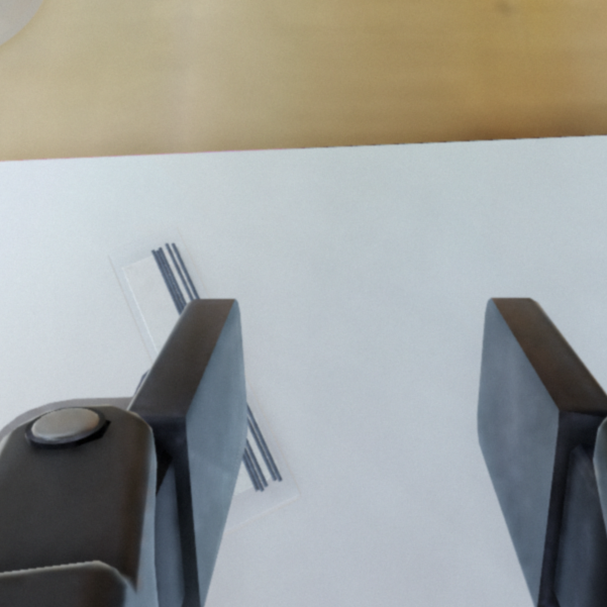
From where the picture was taken, point 237,530 is about 5.6 in away.
The distance from the camera to point 530,234 comes out to 6.6 in.
Point 100,330 sits 6.4 in from the camera.
Point 179,336 lies at roughly 3.4 in from the camera.
The z-distance from the camera to point 501,394 is 3.5 in.
Looking through the camera, point 536,146 is about 7.0 in away.
distance from point 530,234 to point 536,146 is roughly 1.0 in
